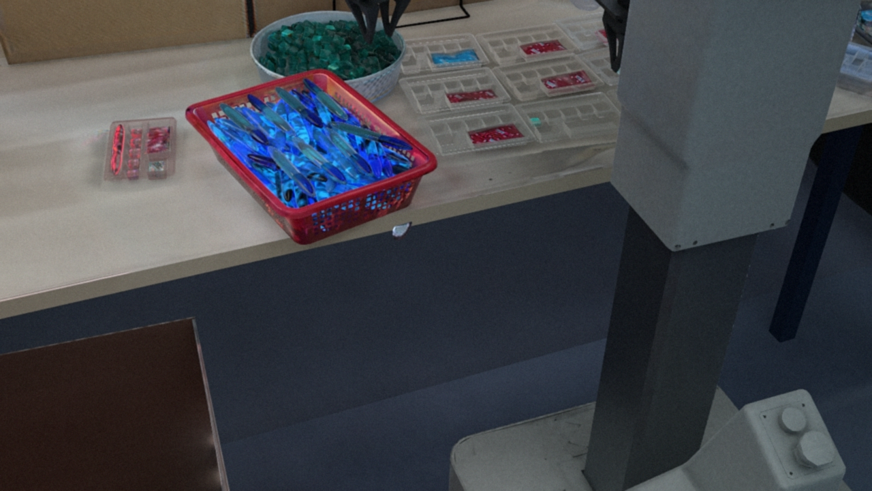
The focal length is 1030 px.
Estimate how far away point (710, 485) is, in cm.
128.0
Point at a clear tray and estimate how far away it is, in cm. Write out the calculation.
Location: (429, 100)
Opposite edges: (406, 97), (501, 84)
Span in the image = sqrt((501 - 406)^2 + (97 - 84)^2) = 96 px
Actual span ≈ 15.1 cm
Distance = focal length * actual span / span in the image = 1030 * 15.1 / 96 = 162.0 cm
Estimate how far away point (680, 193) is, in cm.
113.8
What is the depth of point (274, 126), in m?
1.399
